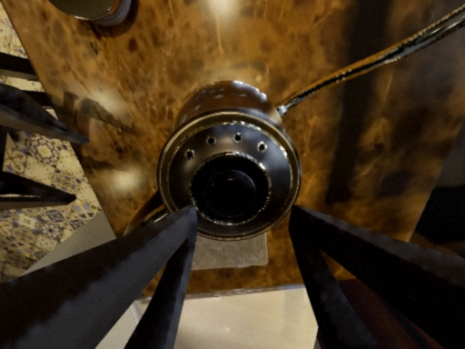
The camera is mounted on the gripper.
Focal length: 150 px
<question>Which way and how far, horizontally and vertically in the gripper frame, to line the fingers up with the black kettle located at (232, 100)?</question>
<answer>You'd move 0.5 cm left and 5.4 cm up.</answer>
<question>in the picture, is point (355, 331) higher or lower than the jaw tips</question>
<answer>Point (355, 331) is lower in the picture.</answer>
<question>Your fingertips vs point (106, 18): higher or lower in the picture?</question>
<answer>In the picture, the fingertips appear lower than point (106, 18).</answer>
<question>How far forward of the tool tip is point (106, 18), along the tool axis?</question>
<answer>Roughly 18.0 cm.</answer>
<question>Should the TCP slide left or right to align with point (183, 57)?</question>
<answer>left</answer>
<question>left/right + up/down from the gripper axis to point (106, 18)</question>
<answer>It's 15.5 cm left and 14.8 cm up in the gripper's frame.</answer>
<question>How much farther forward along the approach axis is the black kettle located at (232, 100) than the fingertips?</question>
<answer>About 7.9 cm along the axis.</answer>
